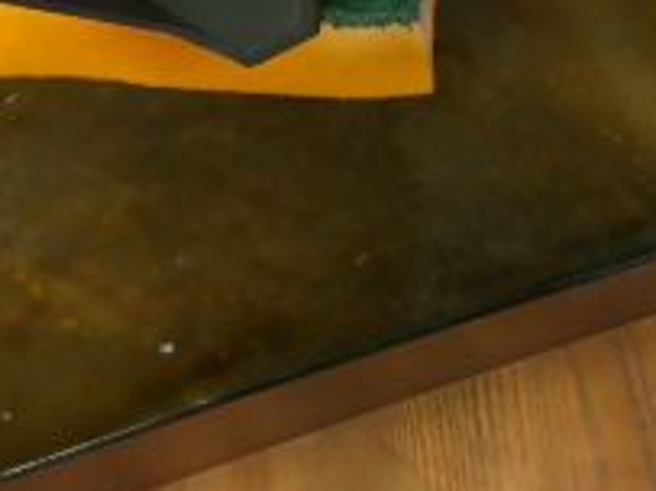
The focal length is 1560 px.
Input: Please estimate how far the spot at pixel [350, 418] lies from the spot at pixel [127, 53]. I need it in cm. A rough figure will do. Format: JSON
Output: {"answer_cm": 8}
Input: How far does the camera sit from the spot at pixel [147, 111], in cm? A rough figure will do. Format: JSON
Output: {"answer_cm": 35}
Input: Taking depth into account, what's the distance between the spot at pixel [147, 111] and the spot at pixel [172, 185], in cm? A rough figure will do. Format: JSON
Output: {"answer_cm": 2}
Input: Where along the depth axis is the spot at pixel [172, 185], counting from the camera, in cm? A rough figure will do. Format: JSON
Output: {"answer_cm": 34}
